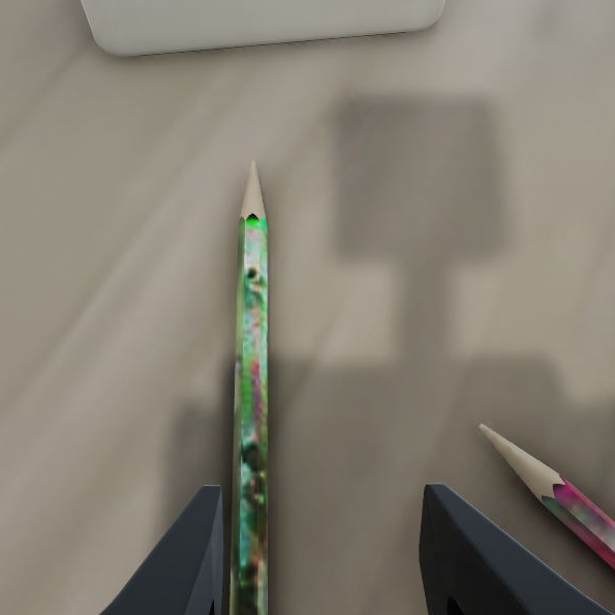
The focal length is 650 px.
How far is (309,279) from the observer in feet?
0.552

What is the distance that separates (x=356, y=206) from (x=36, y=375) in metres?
0.093

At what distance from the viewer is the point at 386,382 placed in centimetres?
16.0

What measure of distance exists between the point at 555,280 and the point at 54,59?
0.522ft

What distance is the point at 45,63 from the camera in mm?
187

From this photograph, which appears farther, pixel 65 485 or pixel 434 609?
pixel 65 485

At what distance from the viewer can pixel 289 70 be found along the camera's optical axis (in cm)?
19.1

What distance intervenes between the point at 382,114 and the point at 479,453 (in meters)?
0.096

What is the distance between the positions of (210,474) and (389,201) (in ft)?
0.277

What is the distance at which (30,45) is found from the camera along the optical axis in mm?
189

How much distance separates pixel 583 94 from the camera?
193 mm

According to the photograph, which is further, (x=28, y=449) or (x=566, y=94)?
(x=566, y=94)

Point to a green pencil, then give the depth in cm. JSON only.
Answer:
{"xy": [250, 399], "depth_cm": 15.0}

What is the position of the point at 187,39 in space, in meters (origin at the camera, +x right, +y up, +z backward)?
(-0.036, 0.081, -0.185)

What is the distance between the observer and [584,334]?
16.7 cm

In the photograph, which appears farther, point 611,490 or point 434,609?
point 611,490

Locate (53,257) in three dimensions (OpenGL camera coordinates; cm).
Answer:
(-6.7, 1.3, -16.6)

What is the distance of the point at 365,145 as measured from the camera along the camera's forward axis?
0.600 feet
